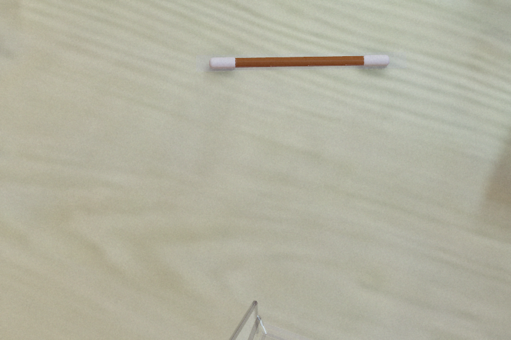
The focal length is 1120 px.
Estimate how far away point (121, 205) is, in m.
0.499
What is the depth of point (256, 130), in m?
0.513
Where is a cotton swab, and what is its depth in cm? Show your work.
Position in the image: (313, 61)
Edges: (195, 63), (406, 60)
Apparent size = √((406 − 195)² + (63 − 60)²) = 211 px
Actual size ≈ 9.8 cm
Distance from the camera = focal length × actual size ÷ apparent size = 1120 × 9.8 ÷ 211 = 52.0 cm
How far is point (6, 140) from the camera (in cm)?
50.7
